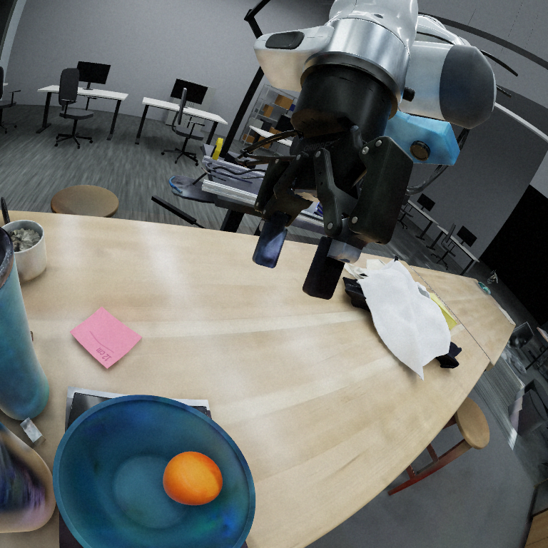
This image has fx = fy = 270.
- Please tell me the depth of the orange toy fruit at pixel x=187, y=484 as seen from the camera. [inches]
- 4.5 inches
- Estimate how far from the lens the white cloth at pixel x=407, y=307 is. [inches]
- 22.3 inches
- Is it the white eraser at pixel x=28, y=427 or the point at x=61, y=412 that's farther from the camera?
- the point at x=61, y=412
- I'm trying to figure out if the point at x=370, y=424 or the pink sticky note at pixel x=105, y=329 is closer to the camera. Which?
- the pink sticky note at pixel x=105, y=329
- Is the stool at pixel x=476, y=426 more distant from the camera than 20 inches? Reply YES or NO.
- YES
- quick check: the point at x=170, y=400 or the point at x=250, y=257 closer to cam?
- the point at x=170, y=400
